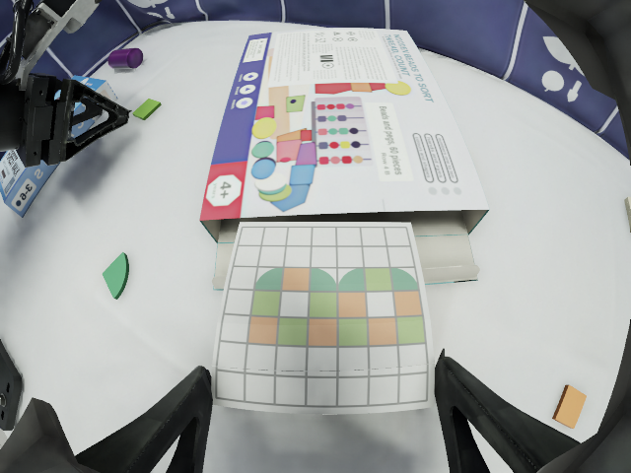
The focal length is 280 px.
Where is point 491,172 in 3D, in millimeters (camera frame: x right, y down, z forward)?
(140, -51, 193)

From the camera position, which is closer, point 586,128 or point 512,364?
point 512,364

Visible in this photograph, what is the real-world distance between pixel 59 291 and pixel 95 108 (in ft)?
0.60

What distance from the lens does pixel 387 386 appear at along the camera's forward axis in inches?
3.75

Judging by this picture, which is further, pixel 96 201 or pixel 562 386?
pixel 96 201

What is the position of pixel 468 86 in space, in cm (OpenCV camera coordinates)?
(16.2, -15.9, 24.1)

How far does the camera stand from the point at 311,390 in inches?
3.77

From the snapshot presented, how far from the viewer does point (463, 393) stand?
72 millimetres

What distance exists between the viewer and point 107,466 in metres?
0.04

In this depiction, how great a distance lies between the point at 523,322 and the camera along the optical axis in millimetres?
145

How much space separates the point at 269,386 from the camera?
0.316 feet

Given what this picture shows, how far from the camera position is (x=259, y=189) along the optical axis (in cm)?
15.5

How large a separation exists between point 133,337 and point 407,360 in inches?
6.53

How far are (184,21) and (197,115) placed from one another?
1.025 feet

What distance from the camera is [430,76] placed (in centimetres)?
19.5

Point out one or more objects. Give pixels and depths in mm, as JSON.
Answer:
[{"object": "pattern card", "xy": [316, 300], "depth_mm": 115}, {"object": "green square tile", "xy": [144, 111], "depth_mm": 239}, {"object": "green quarter circle tile", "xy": [119, 281], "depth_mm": 164}, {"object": "purple cylinder", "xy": [136, 54], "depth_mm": 283}, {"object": "orange square tile", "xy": [569, 406], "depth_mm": 112}]

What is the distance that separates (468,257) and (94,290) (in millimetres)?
267

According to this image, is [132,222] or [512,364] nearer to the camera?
[512,364]
